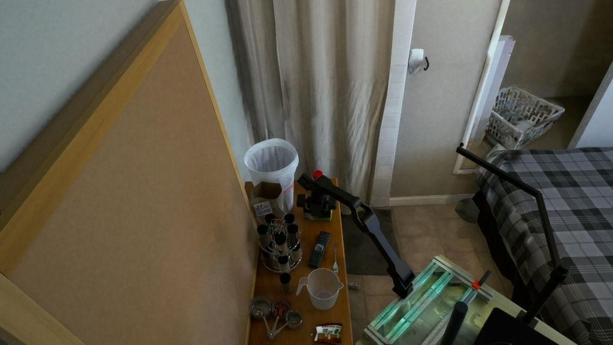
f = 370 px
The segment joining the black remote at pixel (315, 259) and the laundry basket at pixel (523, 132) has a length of two hundred centimetres.
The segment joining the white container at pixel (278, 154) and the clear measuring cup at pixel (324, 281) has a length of sixty-four centimetres.
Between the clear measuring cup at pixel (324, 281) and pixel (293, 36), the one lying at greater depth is pixel (293, 36).
